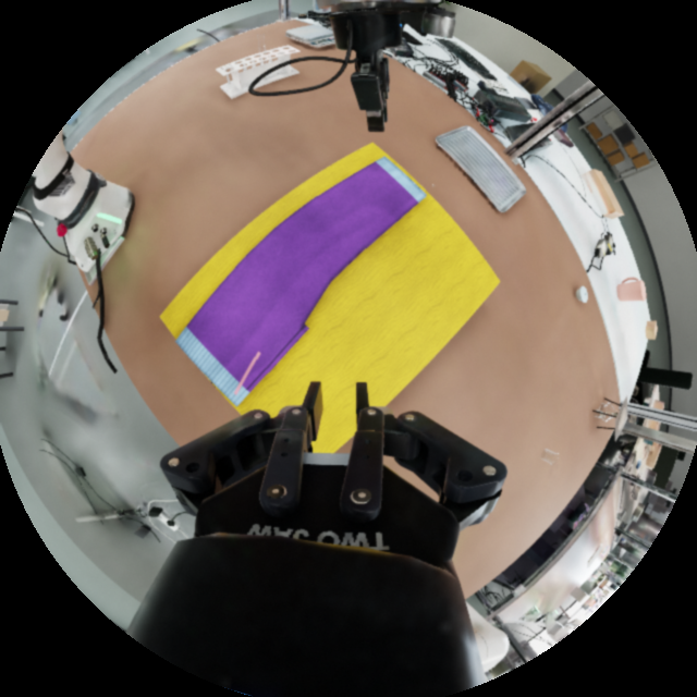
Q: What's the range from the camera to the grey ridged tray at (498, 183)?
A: 47.2 centimetres
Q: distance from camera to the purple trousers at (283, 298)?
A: 34.4 centimetres
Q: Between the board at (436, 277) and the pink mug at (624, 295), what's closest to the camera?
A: the board
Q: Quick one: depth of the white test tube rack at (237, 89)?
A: 36.1 centimetres
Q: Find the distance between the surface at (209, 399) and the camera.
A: 41.5 centimetres
